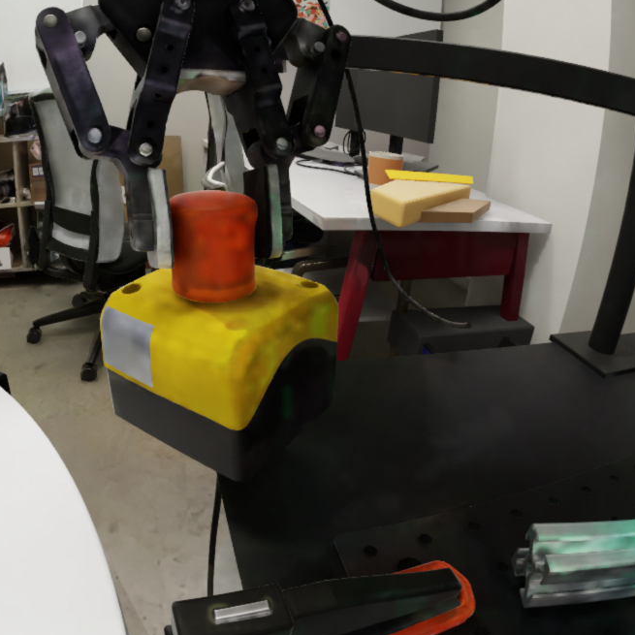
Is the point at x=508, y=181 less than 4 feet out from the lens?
No
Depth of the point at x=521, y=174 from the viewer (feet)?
4.5 feet
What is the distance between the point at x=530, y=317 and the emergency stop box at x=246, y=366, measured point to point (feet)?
4.7 feet
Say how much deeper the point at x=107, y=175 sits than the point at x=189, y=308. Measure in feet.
4.1 feet
